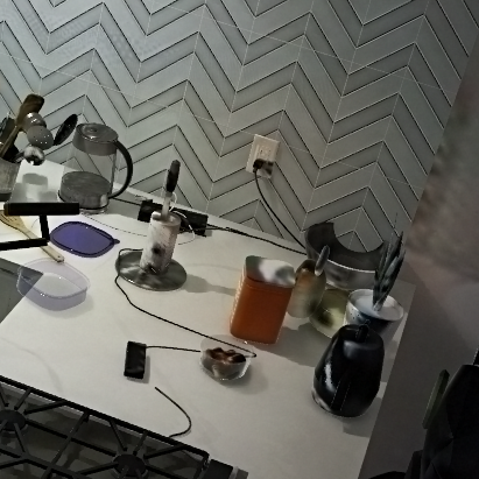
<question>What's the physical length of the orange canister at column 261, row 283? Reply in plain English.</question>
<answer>Probably 0.22 metres.</answer>
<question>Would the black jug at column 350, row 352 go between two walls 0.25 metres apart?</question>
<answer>yes</answer>
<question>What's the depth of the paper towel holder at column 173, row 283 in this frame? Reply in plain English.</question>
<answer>The camera is 3.55 metres from the paper towel holder at column 173, row 283.</answer>
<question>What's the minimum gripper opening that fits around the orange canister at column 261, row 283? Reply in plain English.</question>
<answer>About 0.14 metres, judging by the image.</answer>
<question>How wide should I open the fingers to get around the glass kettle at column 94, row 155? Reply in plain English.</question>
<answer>Around 0.20 metres across.</answer>
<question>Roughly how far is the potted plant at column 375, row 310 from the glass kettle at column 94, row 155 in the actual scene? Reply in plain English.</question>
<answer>It comes to 0.94 metres.</answer>
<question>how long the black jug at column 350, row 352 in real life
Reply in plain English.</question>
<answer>It measures roughly 0.23 metres.</answer>
